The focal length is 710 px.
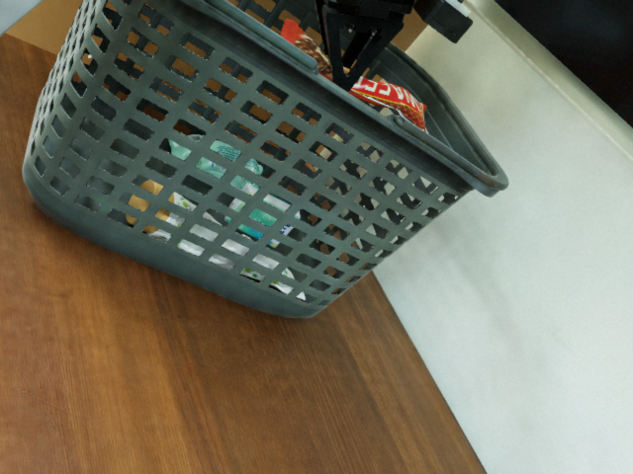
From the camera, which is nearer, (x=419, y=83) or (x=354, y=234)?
(x=354, y=234)

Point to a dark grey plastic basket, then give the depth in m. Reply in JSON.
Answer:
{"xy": [67, 149], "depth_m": 0.603}

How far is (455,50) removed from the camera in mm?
1052

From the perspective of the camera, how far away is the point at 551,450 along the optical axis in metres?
0.797

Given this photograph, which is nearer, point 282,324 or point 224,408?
point 224,408

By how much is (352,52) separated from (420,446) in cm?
43.6

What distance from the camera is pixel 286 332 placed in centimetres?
79.0

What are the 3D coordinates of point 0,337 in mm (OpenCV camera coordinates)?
(-236, 75, 536)

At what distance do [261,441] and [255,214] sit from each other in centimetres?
27.5

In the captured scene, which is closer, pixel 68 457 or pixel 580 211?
pixel 68 457

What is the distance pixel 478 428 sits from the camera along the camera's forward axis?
870mm

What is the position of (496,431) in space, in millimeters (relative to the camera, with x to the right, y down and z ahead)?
(215, 233, 852)

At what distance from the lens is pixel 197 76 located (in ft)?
1.847

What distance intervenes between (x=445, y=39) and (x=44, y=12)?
1.849 ft

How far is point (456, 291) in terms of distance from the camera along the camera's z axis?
944mm

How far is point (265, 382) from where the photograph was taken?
70.1cm

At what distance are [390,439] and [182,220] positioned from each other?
0.324 m

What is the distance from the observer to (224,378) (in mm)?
665
